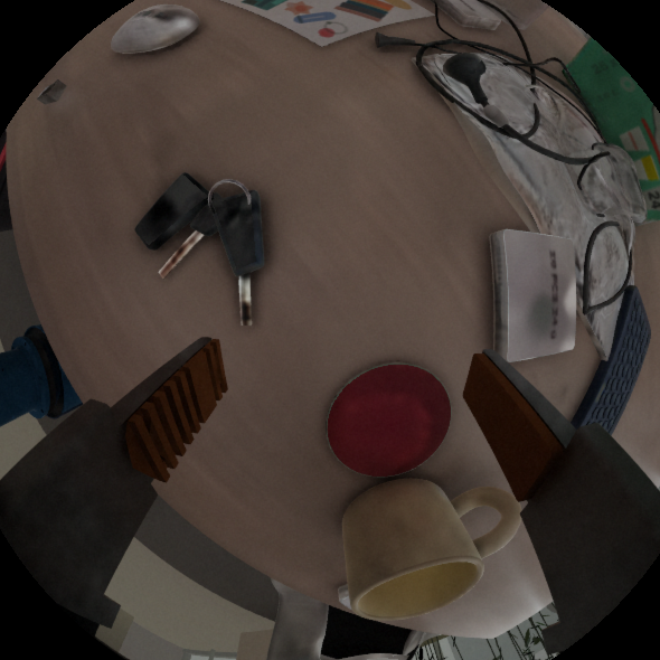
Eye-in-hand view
Between the red round coaster seen at 368,414 and the cream mug seen at 408,568, the greater distance from the camera belongs to the red round coaster.
The blue keyboard seen at 635,335 lies at roughly 16.5 cm from the camera.
The distance from the camera to the small white square box seen at 541,280 comes out to 14.8 cm.
The camera depth at the sticker sheet seen at 332,28 is 12.9 cm.
The surface at 397,462 has a depth from the camera of 17.8 cm.
Seen from the camera, the surface at 330,232 lies at a depth of 15.9 cm.
The distance from the camera to the surface at 173,114 comes out to 14.0 cm.
As the crow flies, the small white square box seen at 541,280 to the red round coaster seen at 368,414 is 15.7 cm.
